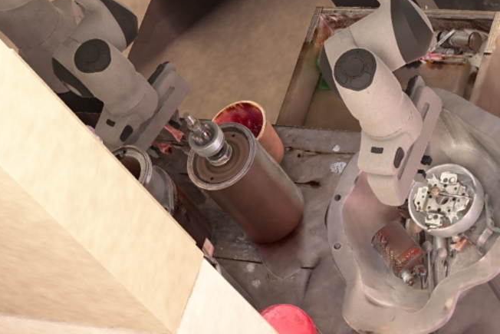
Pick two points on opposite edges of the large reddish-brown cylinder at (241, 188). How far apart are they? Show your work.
Physical size ≈ 12.7 cm
Opposite edges: (220, 208), (274, 159)
Size in pixels = √((274 − 220)² + (208 − 159)²) = 73 px
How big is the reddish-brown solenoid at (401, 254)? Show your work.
Physical size ≈ 10.4 cm
Opposite edges: (379, 228), (420, 276)
Size in pixels = √((420 − 379)² + (276 − 228)²) = 63 px
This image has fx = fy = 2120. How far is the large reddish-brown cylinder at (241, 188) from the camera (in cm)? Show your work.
Distance from the camera = focal length × physical size / size in pixels = 2120 × 12.7 / 73 = 368.8 cm
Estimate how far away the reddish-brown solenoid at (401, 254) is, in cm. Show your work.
Distance from the camera = focal length × physical size / size in pixels = 2120 × 10.4 / 63 = 350.0 cm
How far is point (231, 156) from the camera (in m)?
3.69
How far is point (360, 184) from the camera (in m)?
3.55
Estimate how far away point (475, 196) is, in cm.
348.4
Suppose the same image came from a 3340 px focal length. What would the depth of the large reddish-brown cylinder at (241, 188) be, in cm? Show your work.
Distance from the camera = focal length × physical size / size in pixels = 3340 × 12.7 / 73 = 581.1 cm
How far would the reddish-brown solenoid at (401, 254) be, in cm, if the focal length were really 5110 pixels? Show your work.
Distance from the camera = focal length × physical size / size in pixels = 5110 × 10.4 / 63 = 843.6 cm
